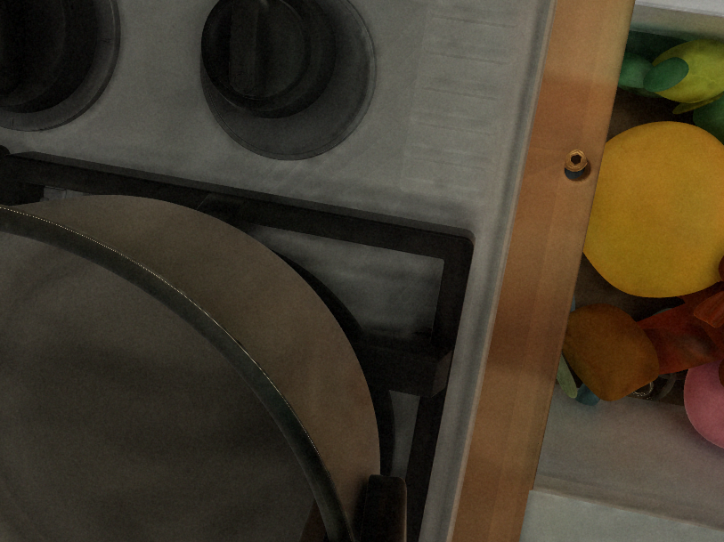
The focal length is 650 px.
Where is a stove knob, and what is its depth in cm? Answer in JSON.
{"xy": [31, 35], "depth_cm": 17.3}
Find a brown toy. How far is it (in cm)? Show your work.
Location: (602, 347)
Edges: (602, 399), (621, 308)
Apparent size = √((621 - 602)² + (399 - 308)²) = 93 px
Physical size ≈ 3.6 cm
Depth = focal length × physical size / apparent size = 650 × 3.6 / 93 = 25.2 cm
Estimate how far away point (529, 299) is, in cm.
19.3
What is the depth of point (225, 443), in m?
0.159
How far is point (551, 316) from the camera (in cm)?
19.2
